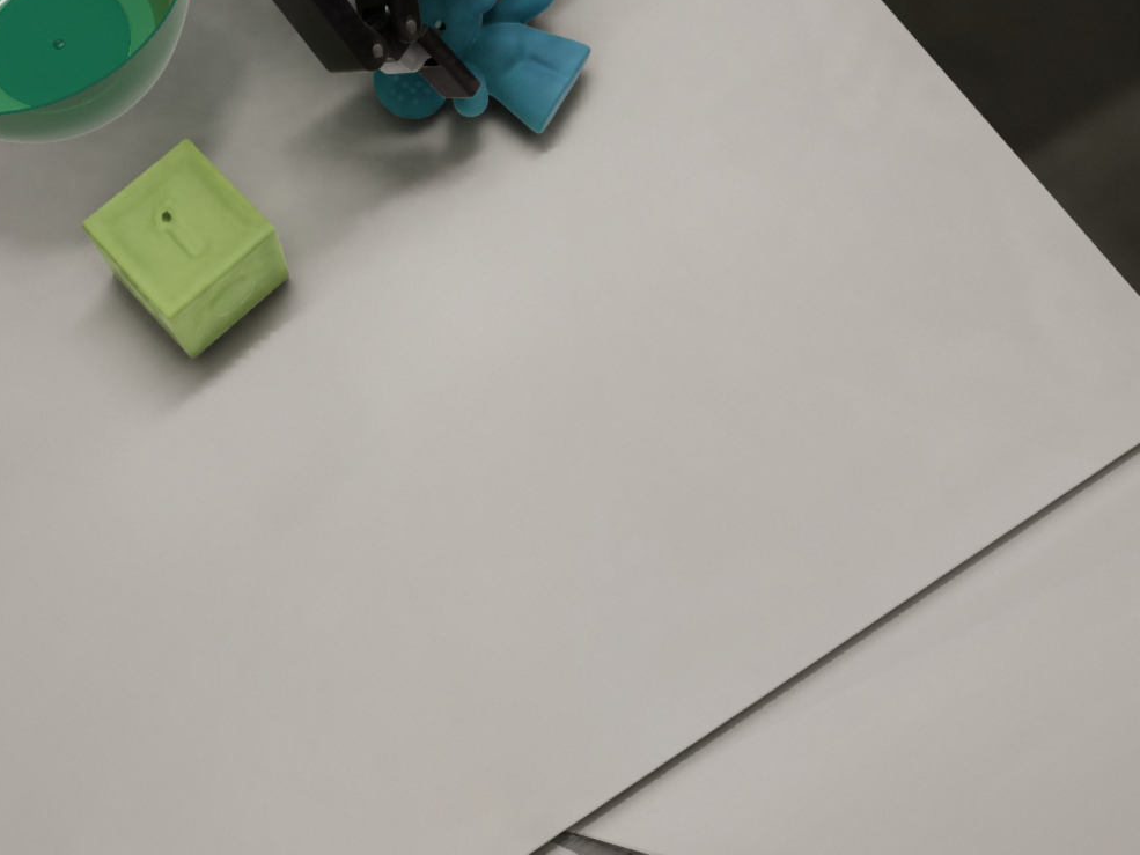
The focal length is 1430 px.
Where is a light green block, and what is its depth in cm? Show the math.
Position in the image: (199, 256)
Opposite edges: (133, 180), (247, 312)
Size in pixels = sqrt((247 - 133)^2 + (312 - 180)^2) = 174 px
Physical size ≈ 7.3 cm
Depth = focal length * physical size / size in pixels = 1430 * 7.3 / 174 = 60.0 cm
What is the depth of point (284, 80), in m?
0.63
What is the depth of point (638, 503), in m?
0.56
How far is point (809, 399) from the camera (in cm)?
57.3
